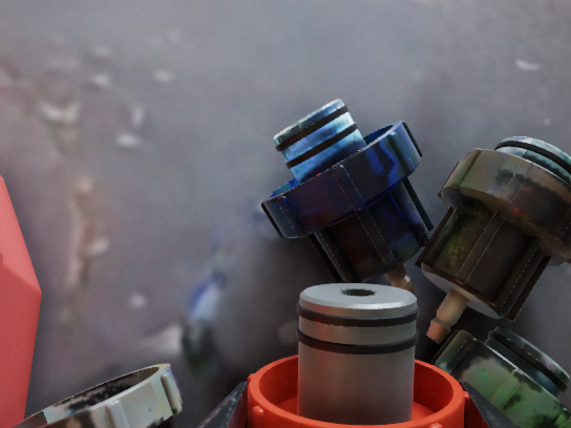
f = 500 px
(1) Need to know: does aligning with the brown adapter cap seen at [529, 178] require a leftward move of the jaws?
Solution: nope
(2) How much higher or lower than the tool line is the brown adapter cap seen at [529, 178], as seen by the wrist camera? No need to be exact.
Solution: 2 inches up
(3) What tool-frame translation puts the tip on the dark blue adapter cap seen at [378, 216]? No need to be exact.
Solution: 0 inches right / 2 inches up / 1 inch forward
